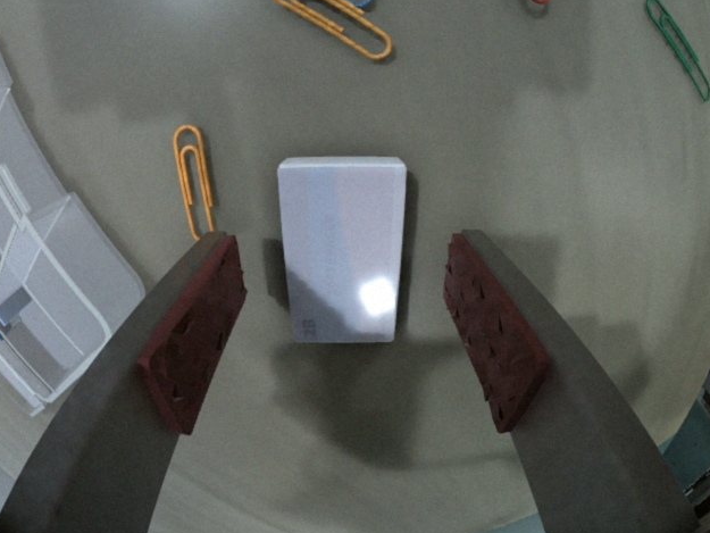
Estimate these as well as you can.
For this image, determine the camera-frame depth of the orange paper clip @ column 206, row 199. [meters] 0.078 m
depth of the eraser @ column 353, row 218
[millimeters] 74 mm
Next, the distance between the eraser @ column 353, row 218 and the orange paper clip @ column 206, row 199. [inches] 1.6 in
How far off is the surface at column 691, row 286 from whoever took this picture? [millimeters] 100 mm
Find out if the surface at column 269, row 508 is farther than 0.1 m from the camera yes
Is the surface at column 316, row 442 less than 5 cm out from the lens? no
